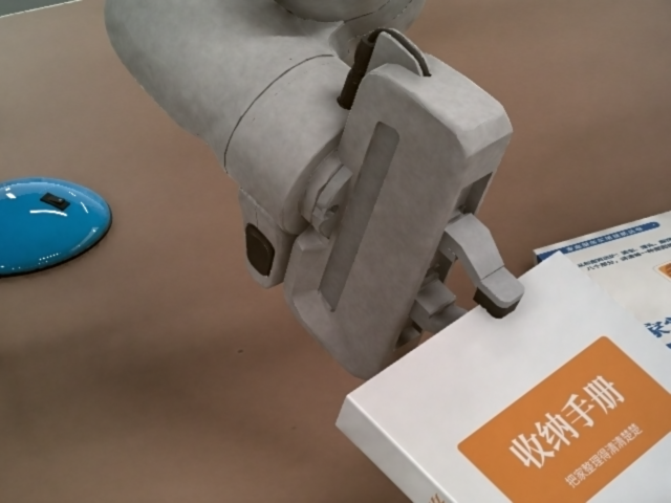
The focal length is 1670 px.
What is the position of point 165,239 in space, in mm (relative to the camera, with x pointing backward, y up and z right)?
(-1292, 9, -132)

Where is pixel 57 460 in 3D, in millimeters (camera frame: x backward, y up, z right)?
(-1052, -132, -176)

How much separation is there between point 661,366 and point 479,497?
13.7 centimetres

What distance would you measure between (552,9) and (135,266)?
562 mm

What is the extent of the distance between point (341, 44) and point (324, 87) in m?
0.06

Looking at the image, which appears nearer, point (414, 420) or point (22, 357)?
point (414, 420)

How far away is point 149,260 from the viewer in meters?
1.27

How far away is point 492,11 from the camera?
1.63 metres

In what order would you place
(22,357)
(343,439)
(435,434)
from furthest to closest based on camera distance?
(22,357) → (343,439) → (435,434)

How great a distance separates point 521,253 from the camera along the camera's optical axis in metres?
1.21

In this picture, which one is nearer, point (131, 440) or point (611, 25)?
point (131, 440)

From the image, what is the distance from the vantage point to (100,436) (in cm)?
107.0

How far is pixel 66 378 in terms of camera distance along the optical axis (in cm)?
113.4

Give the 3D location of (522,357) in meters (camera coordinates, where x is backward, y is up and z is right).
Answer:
(-0.823, -0.053, 0.092)

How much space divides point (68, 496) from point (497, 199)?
1.440 feet

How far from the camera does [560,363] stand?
0.83 metres

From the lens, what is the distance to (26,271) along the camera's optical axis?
4.144ft

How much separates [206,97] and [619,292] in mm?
366

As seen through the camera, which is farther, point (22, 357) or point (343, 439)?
point (22, 357)

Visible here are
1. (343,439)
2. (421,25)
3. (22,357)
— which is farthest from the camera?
(421,25)

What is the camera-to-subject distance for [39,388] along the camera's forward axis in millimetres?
1127

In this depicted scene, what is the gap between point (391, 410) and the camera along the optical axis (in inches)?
30.83

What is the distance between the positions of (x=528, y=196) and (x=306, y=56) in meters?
0.45
